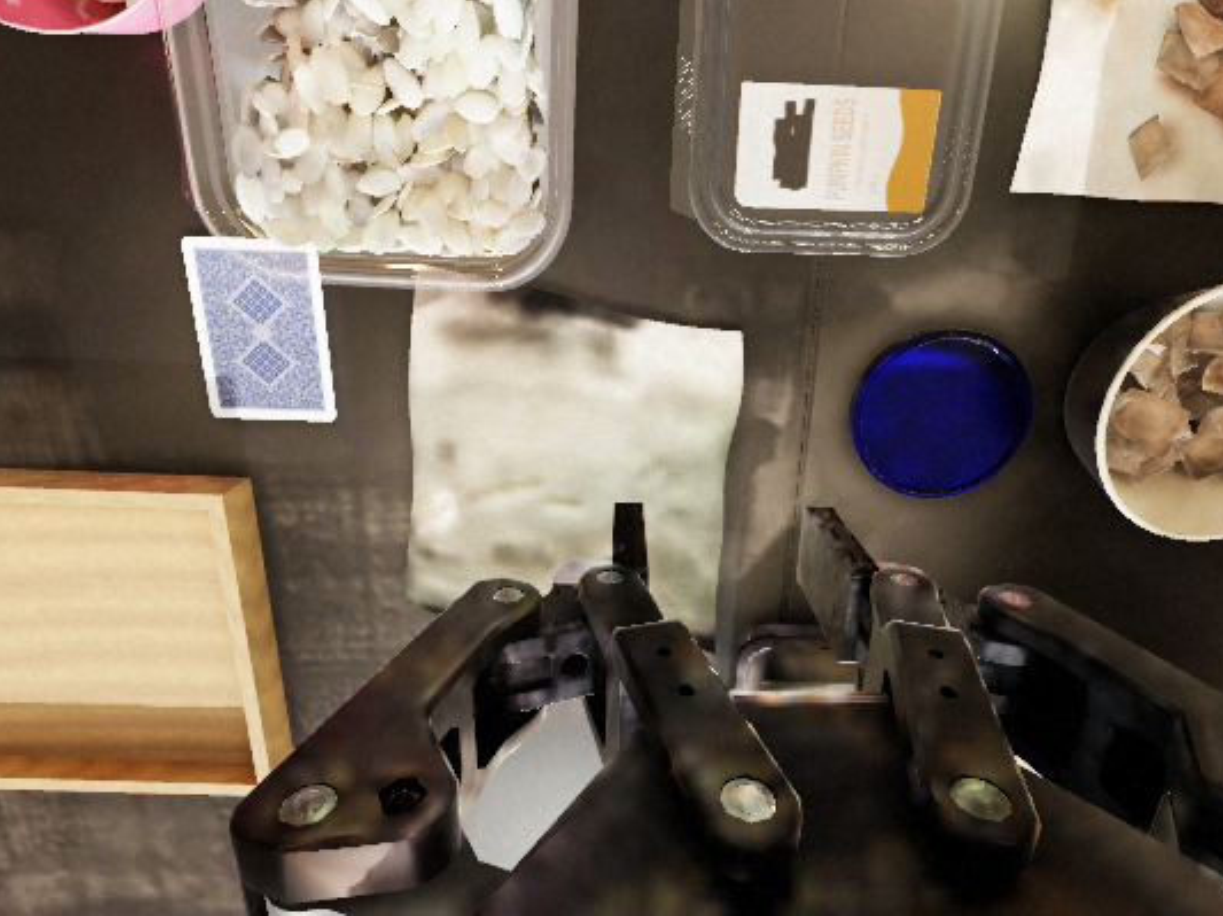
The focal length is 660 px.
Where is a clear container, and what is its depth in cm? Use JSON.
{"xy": [184, 67], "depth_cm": 23.6}
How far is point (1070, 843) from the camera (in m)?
0.075
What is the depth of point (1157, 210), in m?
0.312
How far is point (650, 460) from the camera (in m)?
0.347
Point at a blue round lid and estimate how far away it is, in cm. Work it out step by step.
Location: (937, 391)
Opposite edges: (875, 477), (1006, 346)
Size in pixels = sqrt((1006 - 875)^2 + (477 - 346)^2) = 185 px
Actual size ≈ 8.7 cm
Distance from the camera = focal length * actual size / size in pixels = 660 * 8.7 / 185 = 31.0 cm
